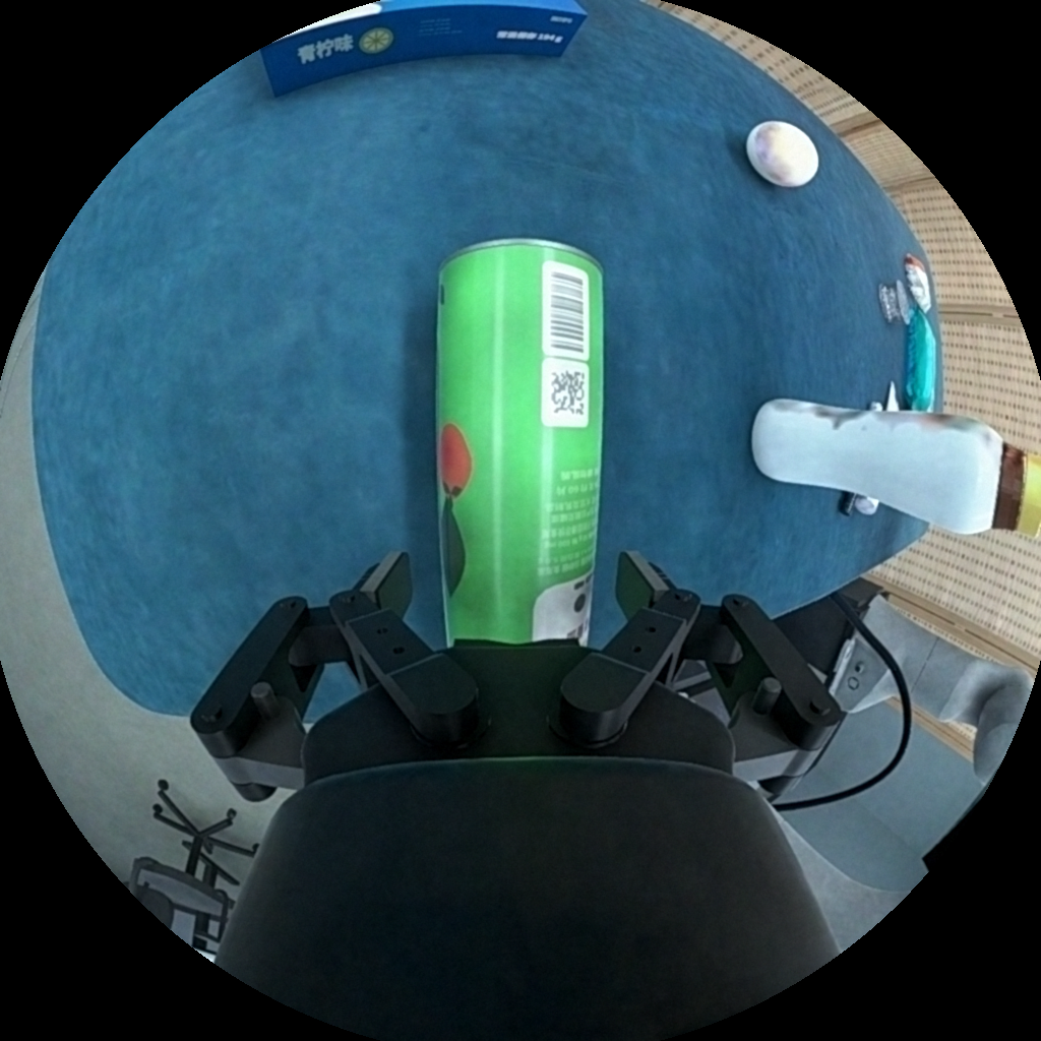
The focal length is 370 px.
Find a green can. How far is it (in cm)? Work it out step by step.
Position in the image: (497, 577)
Opposite edges: (437, 443), (600, 443)
Apparent span = 600 - 437 = 163 px
Physical span: about 5.9 cm
Depth = focal length * physical span / apparent span = 370 * 5.9 / 163 = 13.4 cm
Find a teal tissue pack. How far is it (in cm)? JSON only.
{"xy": [914, 386], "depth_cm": 29.0}
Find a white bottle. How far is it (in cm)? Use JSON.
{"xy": [924, 469], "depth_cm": 10.6}
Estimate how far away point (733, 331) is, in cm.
20.2
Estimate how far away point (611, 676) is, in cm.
6.1
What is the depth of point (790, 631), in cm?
51.7
